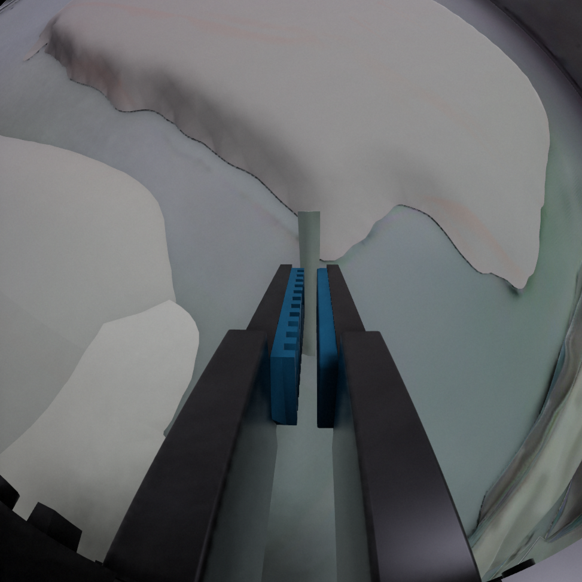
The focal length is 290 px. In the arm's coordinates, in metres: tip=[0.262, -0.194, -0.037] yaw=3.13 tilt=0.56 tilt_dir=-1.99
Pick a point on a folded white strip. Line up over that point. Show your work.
Folded white strip: pixel (564, 446)
Going straight down, the gripper lands at: (286, 302)
Error right in the image ≈ 0.233 m
Error up in the image ≈ -0.121 m
Image right, in the arm's axes = (cos(yaw), sin(yaw)) = (cos(3.13), sin(3.13)) = (-1.000, 0.012)
Image up, in the arm's axes = (-sin(yaw), cos(yaw)) = (-0.012, -1.000)
Move = error right * image right + error up * image up = 0.233 * (-1.000, 0.012) + (-0.121) * (-0.012, -1.000) = (-0.232, 0.124) m
New position = tip + move = (0.262, -0.194) + (-0.232, 0.124) = (0.030, -0.070) m
Length of the move = sqrt((-0.232)^2 + 0.124^2) = 0.263 m
Lined up before moving (within 0.02 m)? 0.263 >= 0.02, so no
